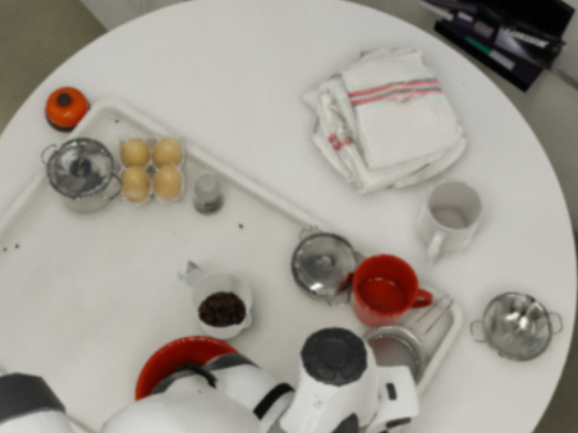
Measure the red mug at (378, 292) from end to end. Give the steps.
Actual span: about 10.3 cm
Edge pixels: (352, 308), (414, 272)
Span in pixels = sqrt((414 - 352)^2 + (308 - 272)^2) = 72 px
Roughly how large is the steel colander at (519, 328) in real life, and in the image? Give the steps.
Actual span: about 10.0 cm
Edge pixels: (485, 306), (547, 347)
Span in pixels = sqrt((547 - 485)^2 + (347 - 306)^2) = 74 px
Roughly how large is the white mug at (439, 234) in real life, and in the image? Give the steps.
Actual span: about 13.2 cm
Edge pixels: (425, 264), (466, 182)
Span in pixels = sqrt((466 - 425)^2 + (264 - 182)^2) = 92 px
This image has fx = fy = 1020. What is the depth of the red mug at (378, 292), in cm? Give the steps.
Depth = focal length * actual span / span in pixels = 1020 * 10.3 / 72 = 145.9 cm
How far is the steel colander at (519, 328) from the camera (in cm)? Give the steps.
Depth = focal length * actual span / span in pixels = 1020 * 10.0 / 74 = 137.8 cm
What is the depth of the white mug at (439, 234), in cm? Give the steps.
Depth = focal length * actual span / span in pixels = 1020 * 13.2 / 92 = 146.3 cm
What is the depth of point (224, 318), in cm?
144.1
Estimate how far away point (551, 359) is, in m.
1.457
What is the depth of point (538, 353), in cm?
141.9
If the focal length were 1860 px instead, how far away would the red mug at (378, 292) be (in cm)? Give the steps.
Depth = focal length * actual span / span in pixels = 1860 * 10.3 / 72 = 266.1 cm
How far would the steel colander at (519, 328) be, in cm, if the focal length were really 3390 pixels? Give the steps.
Depth = focal length * actual span / span in pixels = 3390 * 10.0 / 74 = 458.1 cm
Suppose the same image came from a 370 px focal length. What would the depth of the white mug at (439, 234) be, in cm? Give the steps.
Depth = focal length * actual span / span in pixels = 370 * 13.2 / 92 = 53.1 cm
